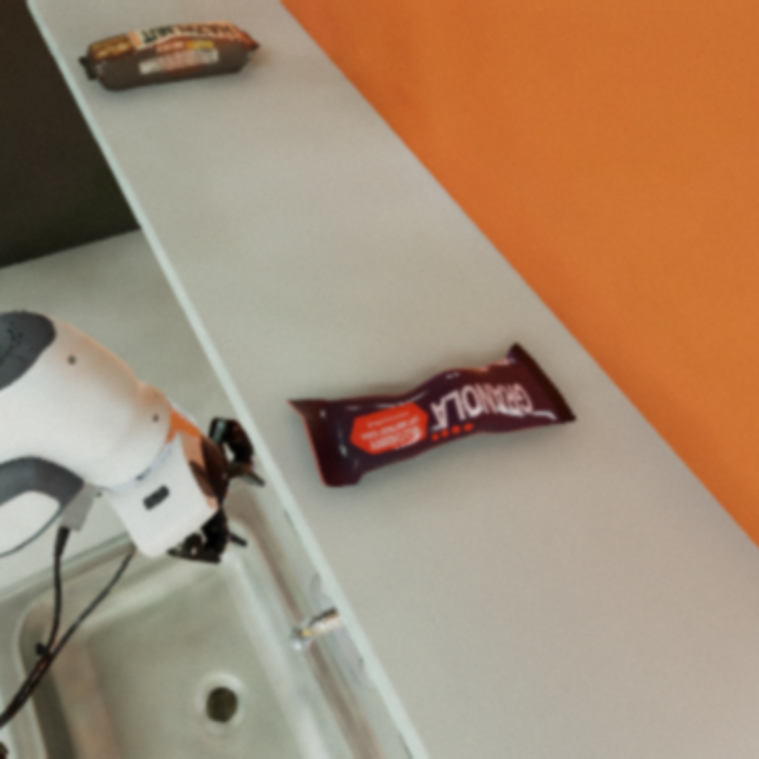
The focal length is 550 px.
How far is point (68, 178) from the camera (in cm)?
86.5
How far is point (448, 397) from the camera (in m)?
0.268
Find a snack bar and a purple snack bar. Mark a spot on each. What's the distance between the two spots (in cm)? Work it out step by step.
Snack bar: at (114, 53), depth ~ 37.7 cm
Purple snack bar: at (515, 380), depth ~ 28.4 cm
Difference across the image ~ 32.7 cm
Depth difference = 37.7 - 28.4 = 9.3 cm
Distance = sqrt(difference across the image**2 + depth difference**2) = sqrt(32.7**2 + 9.3**2) = 34.0 cm
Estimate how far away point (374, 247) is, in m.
0.350
